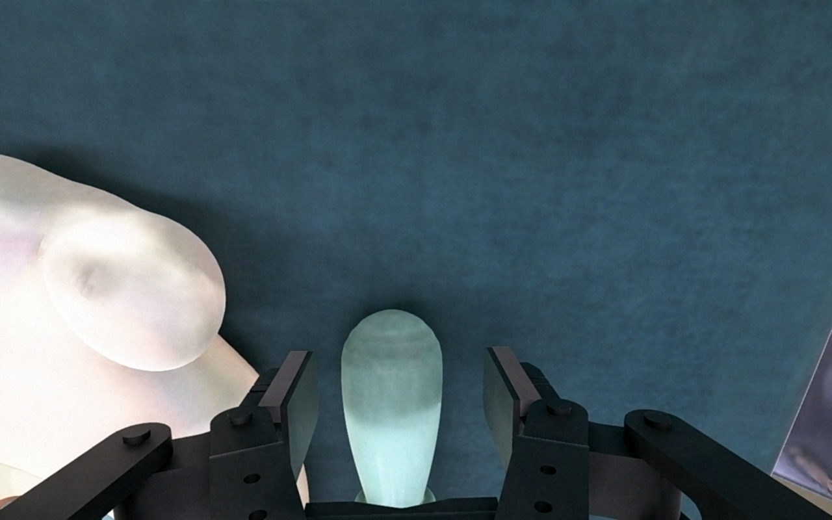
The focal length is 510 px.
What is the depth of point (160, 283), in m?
0.112
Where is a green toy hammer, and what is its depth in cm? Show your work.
Position in the image: (381, 400)
Edges: (344, 408), (440, 408)
Apparent size = 440 - 344 = 96 px
Physical size ≈ 2.9 cm
Distance = focal length * physical size / apparent size = 510 * 2.9 / 96 = 15.4 cm
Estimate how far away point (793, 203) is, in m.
0.162
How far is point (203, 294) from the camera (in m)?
0.122
